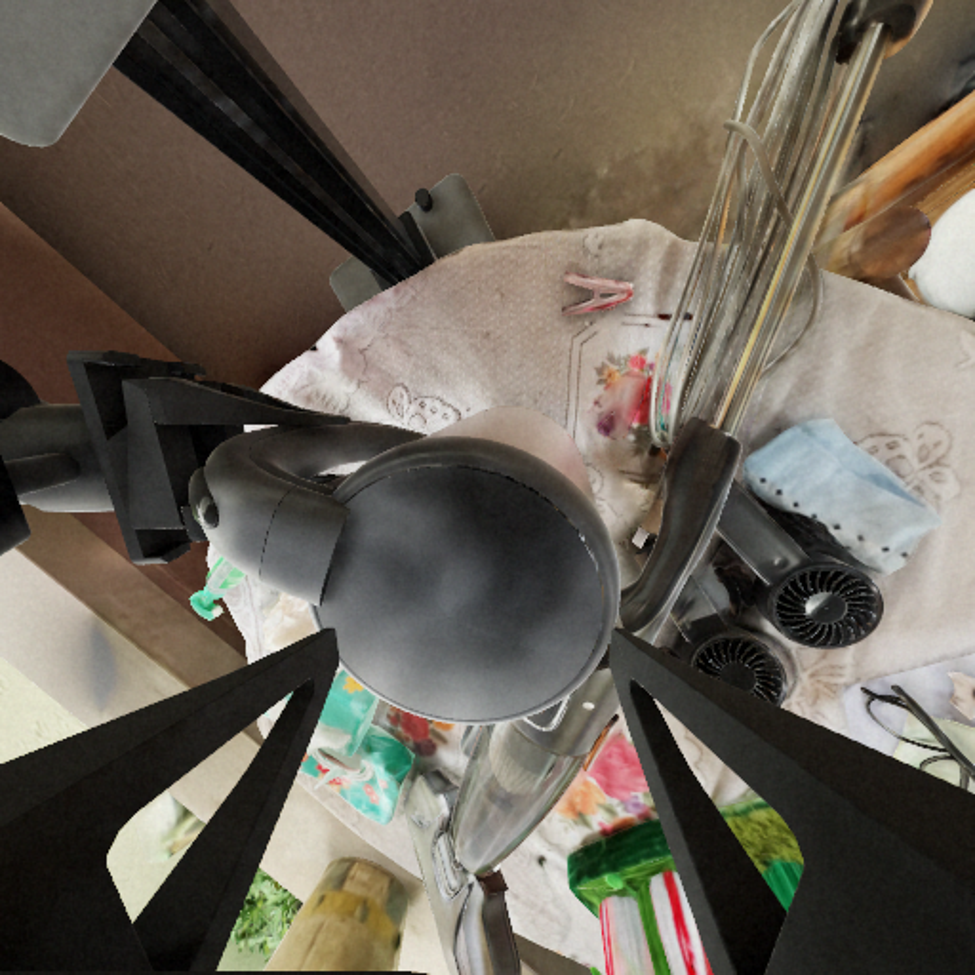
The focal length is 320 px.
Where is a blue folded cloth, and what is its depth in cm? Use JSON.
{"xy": [871, 496], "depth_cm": 27.3}
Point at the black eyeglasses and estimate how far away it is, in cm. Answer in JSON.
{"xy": [905, 718], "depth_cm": 31.7}
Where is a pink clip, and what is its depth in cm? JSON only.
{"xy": [595, 305], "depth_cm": 27.8}
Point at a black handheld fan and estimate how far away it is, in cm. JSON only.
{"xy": [804, 585], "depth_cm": 29.2}
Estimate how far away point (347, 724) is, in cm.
38.3
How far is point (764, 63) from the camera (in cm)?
80.7
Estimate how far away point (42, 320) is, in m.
0.98
